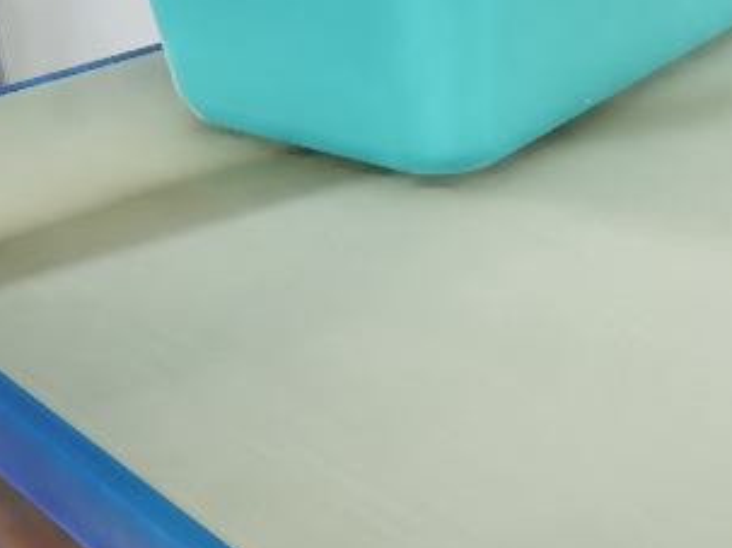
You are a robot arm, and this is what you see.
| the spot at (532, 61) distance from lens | 40.2 cm. |
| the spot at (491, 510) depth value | 27.7 cm. |
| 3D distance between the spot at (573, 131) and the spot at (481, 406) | 14.4 cm. |
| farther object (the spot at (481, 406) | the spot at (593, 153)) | The spot at (593, 153). |
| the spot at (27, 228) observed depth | 40.2 cm. |
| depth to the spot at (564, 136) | 43.0 cm. |
